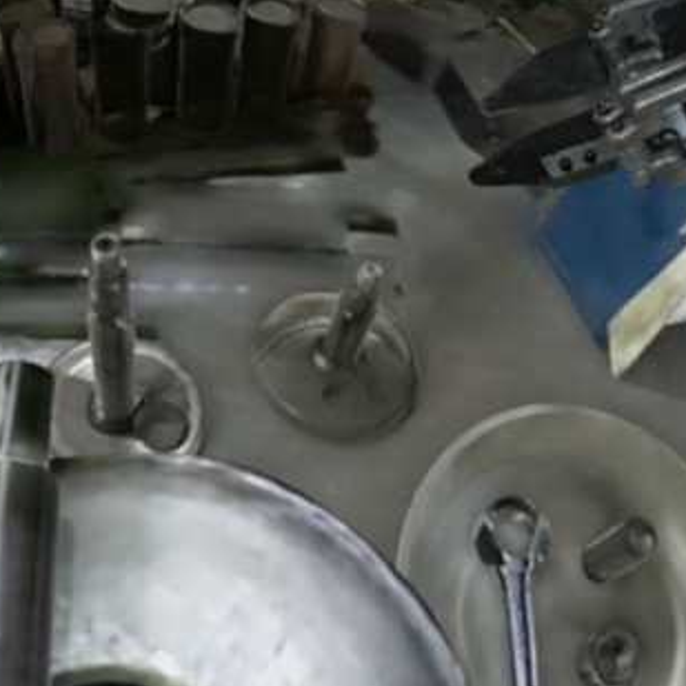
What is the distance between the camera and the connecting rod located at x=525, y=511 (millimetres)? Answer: ~423 mm
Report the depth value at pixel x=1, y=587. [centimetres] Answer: ~13.4 cm
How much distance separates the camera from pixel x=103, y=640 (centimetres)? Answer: ~15.5 cm
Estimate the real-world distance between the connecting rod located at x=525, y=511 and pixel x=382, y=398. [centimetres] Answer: ~10.3 cm
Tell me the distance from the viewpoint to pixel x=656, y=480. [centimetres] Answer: ~44.4 cm
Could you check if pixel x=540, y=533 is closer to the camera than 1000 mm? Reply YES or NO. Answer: YES
